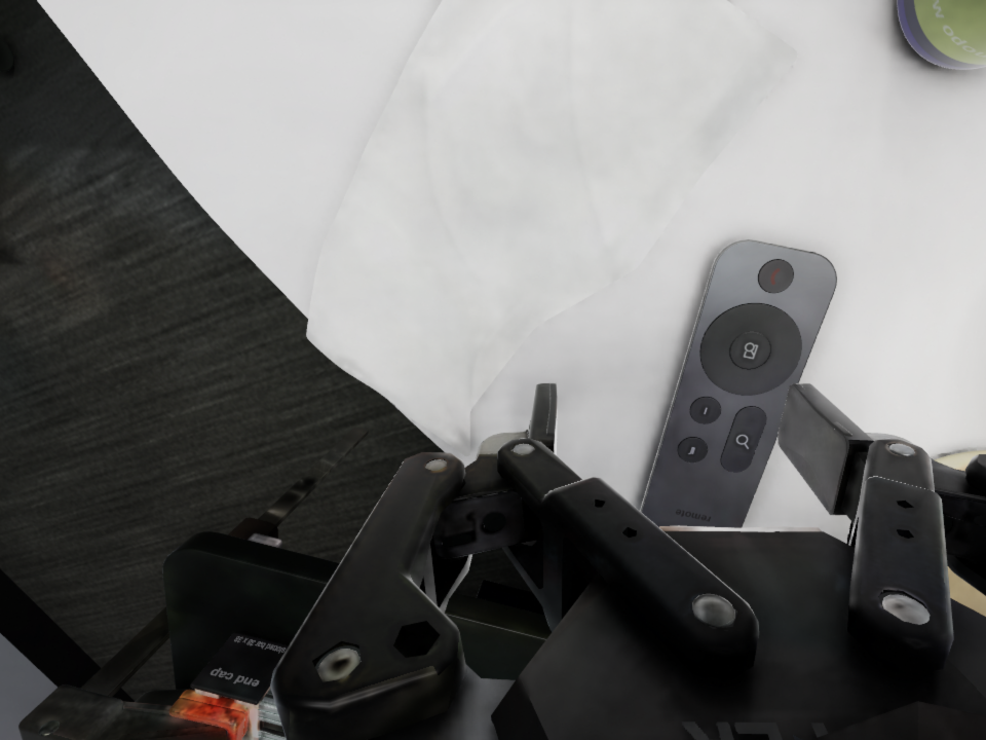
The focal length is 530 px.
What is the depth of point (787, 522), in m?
0.250
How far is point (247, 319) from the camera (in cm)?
112.2
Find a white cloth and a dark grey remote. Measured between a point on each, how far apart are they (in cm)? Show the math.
White cloth: at (532, 215), depth ~ 21.1 cm
Dark grey remote: at (744, 374), depth ~ 21.7 cm
Offset across the image ~ 10.7 cm
Depth offset = 21.7 - 21.1 = 0.6 cm
Straight-line distance = sqrt(offset across the image**2 + depth offset**2) = sqrt(10.7**2 + 0.6**2) = 10.7 cm
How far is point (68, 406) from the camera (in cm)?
126.8
